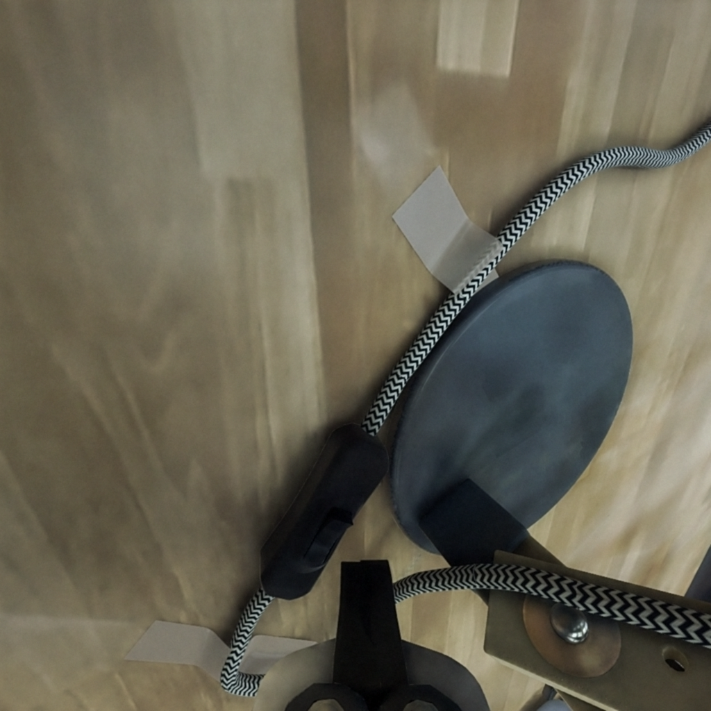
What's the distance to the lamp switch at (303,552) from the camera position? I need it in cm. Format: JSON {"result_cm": 10.4}
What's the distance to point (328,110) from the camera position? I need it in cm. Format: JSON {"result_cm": 8.4}
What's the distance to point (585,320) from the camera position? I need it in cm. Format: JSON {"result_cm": 14.4}
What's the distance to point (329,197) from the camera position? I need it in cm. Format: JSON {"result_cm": 9.1}
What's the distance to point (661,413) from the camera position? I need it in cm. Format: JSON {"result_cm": 23.9}
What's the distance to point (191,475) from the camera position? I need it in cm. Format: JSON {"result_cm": 10.0}
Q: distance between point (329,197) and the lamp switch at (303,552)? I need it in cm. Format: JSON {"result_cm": 10.4}
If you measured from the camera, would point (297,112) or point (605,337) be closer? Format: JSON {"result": "point (297,112)"}
